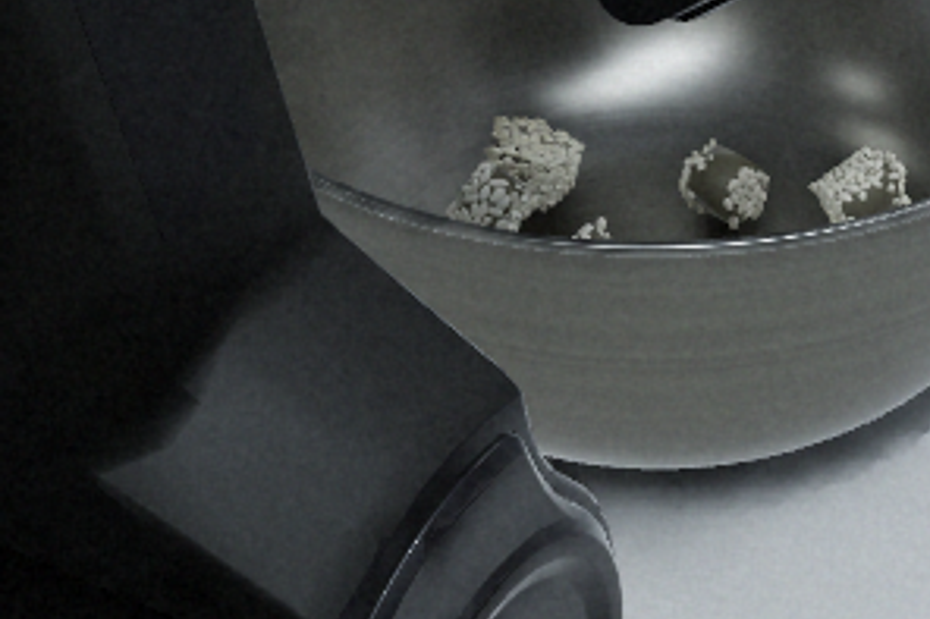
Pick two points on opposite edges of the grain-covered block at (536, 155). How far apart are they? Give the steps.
True size: about 2.5 cm
Edges: (498, 116), (569, 188)
Size in pixels = sqrt((569 - 498)^2 + (188 - 116)^2) = 101 px
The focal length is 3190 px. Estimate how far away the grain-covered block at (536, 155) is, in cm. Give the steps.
Depth = focal length * true size / size in pixels = 3190 * 2.5 / 101 = 79.0 cm
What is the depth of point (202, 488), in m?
0.359
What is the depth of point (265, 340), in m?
0.366
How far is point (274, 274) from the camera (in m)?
0.369
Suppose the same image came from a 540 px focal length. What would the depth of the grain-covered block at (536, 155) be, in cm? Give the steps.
Depth = focal length * true size / size in pixels = 540 * 2.5 / 101 = 13.4 cm
